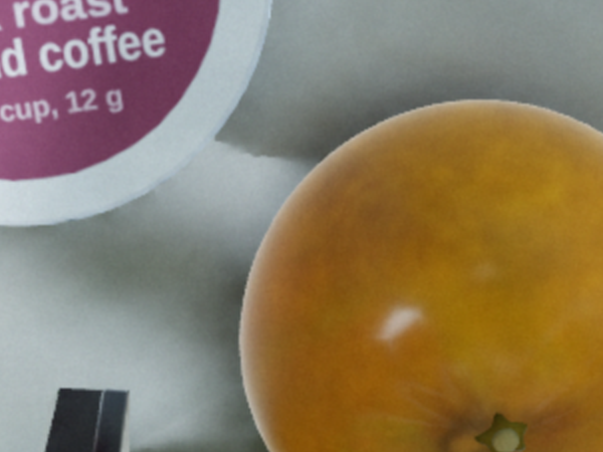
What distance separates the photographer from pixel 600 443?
0.187 meters

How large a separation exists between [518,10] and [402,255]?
0.048m

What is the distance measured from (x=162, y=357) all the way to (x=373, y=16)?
0.052 m

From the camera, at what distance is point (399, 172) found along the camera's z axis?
0.187 m

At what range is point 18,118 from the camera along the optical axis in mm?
171

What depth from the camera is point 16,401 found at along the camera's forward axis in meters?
0.229

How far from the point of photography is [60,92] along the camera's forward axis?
0.170 m

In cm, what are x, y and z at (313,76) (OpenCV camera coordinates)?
(0.1, -1.8, 21.7)

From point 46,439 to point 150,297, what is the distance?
8.1 cm

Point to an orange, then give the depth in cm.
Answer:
(566,329), 18.0 cm

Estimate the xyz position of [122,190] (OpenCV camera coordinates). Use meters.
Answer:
(-0.018, -0.004, 0.174)

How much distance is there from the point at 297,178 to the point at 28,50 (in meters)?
0.059

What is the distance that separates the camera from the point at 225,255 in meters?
0.224

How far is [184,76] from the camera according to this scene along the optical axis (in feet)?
0.560

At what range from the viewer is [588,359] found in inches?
7.16
